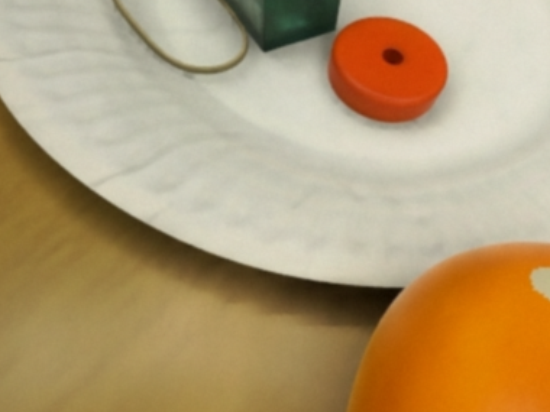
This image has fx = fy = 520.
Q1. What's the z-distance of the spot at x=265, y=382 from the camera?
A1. 12.1 cm

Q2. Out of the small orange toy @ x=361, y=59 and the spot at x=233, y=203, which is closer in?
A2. the spot at x=233, y=203

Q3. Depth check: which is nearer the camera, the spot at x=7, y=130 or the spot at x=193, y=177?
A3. the spot at x=193, y=177

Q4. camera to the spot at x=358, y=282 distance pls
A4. 11.3 cm

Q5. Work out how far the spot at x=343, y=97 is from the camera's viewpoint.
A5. 15.3 cm

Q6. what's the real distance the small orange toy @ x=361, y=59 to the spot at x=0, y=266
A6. 10.2 cm

